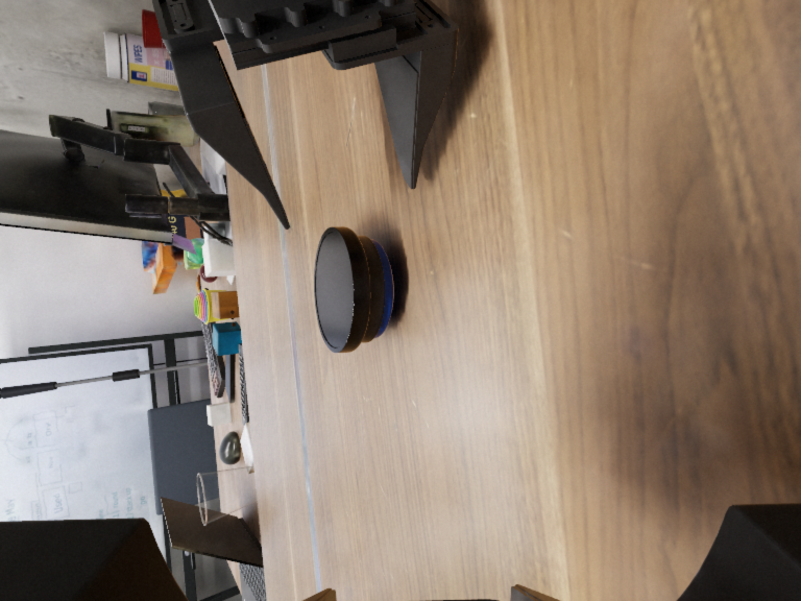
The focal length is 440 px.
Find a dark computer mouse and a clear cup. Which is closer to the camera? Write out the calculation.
Dark computer mouse: pixel (229, 441), depth ≈ 105.3 cm
Clear cup: pixel (222, 486), depth ≈ 78.2 cm
Depths: 78.2 < 105.3
Answer: clear cup
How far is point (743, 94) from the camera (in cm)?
13.5
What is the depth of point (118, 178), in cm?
104.5
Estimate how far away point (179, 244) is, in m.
0.978
